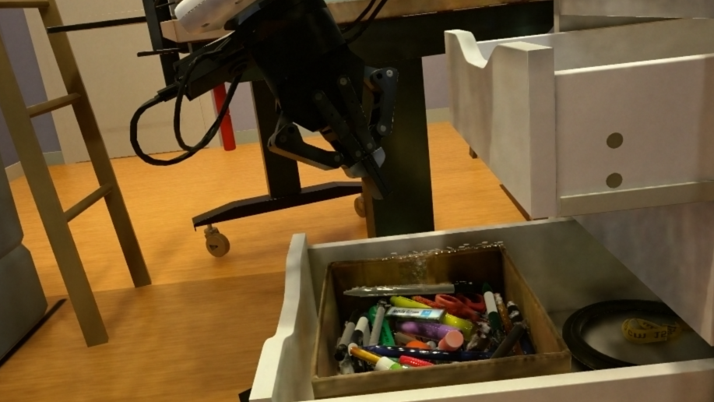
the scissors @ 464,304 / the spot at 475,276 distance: 0.041 metres.
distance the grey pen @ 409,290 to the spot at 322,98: 0.276 metres.
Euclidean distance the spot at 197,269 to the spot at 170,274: 0.082 metres.
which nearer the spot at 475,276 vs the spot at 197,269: The spot at 475,276.
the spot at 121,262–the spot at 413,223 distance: 1.373 metres.
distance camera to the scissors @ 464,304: 0.662 metres.
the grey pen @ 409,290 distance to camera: 0.680 metres.
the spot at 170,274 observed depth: 1.887 metres.
